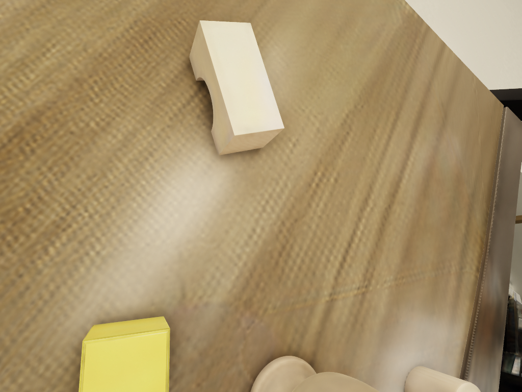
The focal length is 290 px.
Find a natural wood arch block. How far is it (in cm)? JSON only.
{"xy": [241, 82], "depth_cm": 14.5}
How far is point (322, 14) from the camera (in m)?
0.22
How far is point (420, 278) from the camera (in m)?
0.21
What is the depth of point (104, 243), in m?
0.13
